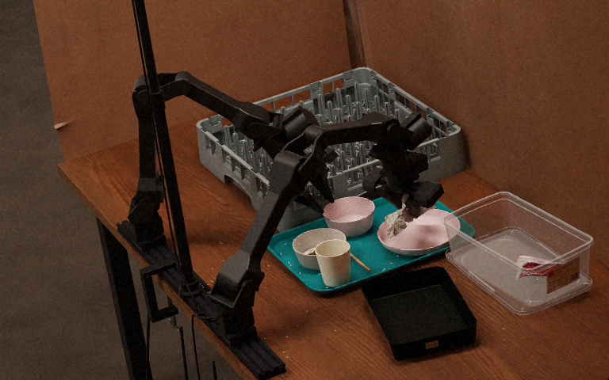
The black bin at (x=425, y=321) lies at roughly 12.9 feet from the camera.
The camera is separated from the white cup at (x=331, y=267) by 13.4 feet.
The z-distance from the camera to the pale pink bowl at (x=336, y=216) is 14.3 feet.
The vector from the black bin at (x=425, y=321) to point (x=87, y=233) has a length of 7.7 feet.
From the clear plastic container at (x=521, y=309) to the white cup at (x=331, y=267) it is 1.4 feet.
The clear plastic bin at (x=484, y=227) sits 13.7 feet from the camera.
The clear plastic container at (x=521, y=309) is at a depth of 12.9 feet.
Weighing point (x=139, y=43) against point (x=229, y=199) for camera distance, the nearer is point (x=139, y=43).
